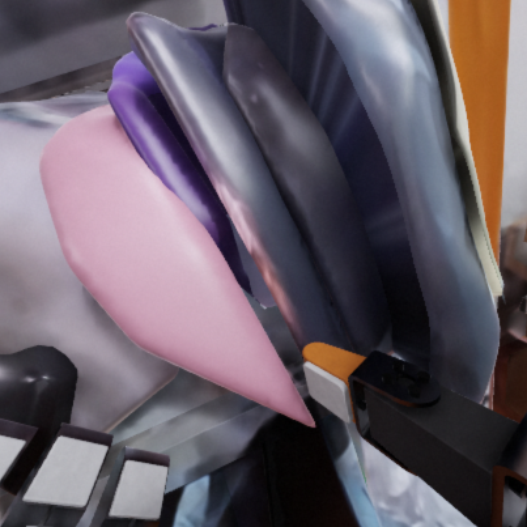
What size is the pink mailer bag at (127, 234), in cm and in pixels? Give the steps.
Real size ≈ 20.0 cm
Edge pixels: (51, 137), (257, 402)
Apparent size = √((257 - 51)² + (402 - 137)²) = 336 px
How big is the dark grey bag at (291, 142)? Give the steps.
Real size ≈ 25.7 cm
Edge pixels: (233, 22), (393, 352)
Apparent size = √((393 - 233)² + (352 - 22)²) = 367 px
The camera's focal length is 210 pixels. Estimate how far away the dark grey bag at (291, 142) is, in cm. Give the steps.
Depth = focal length × real size / apparent size = 210 × 25.7 / 367 = 14.7 cm
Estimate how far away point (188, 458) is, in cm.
17.4
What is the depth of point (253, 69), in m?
0.13
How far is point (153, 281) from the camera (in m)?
0.11
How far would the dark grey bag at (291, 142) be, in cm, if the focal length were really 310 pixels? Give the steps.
Depth = focal length × real size / apparent size = 310 × 25.7 / 367 = 21.7 cm
